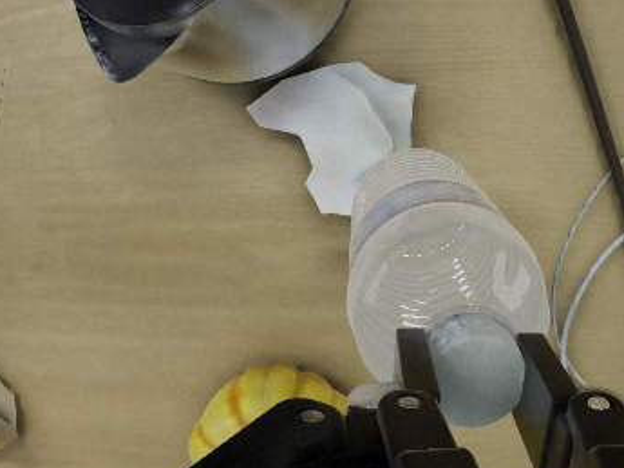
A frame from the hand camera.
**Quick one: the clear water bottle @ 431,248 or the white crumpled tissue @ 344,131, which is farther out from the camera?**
The white crumpled tissue

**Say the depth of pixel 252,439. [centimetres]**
10.6 centimetres

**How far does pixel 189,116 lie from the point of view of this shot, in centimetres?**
41.5 centimetres

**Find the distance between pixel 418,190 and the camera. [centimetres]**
22.4 centimetres

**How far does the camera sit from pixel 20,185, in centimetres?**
44.1 centimetres

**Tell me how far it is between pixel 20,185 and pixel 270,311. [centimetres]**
20.3 centimetres

